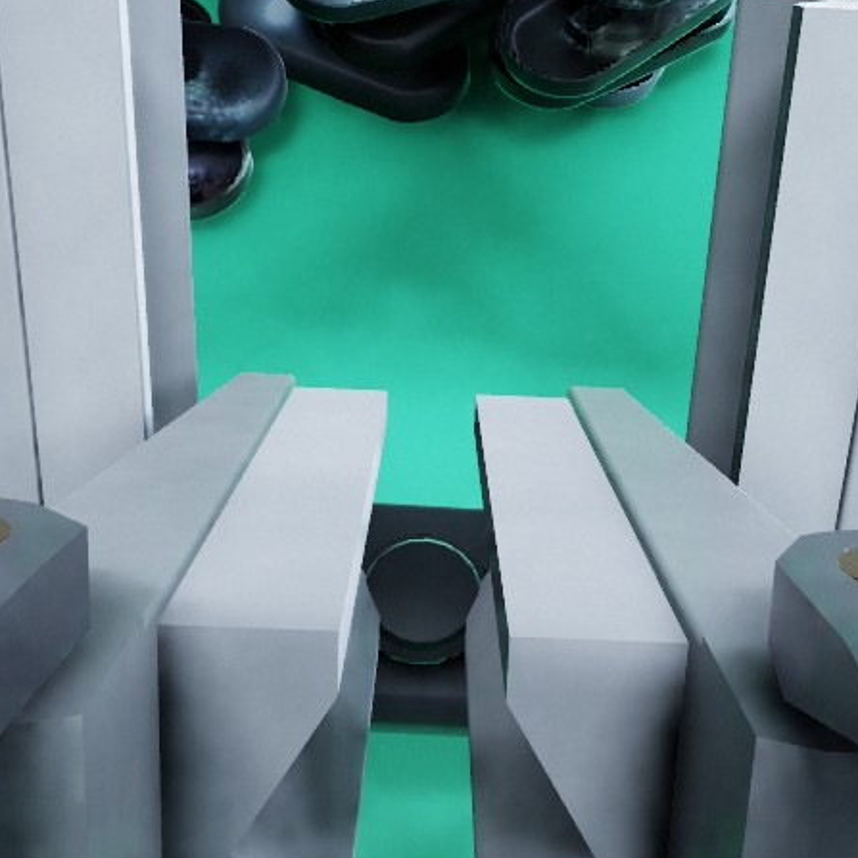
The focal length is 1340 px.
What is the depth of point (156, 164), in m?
0.10
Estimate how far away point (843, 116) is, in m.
0.09
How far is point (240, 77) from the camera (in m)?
0.21
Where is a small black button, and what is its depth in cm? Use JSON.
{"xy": [442, 576], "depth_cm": 11.2}
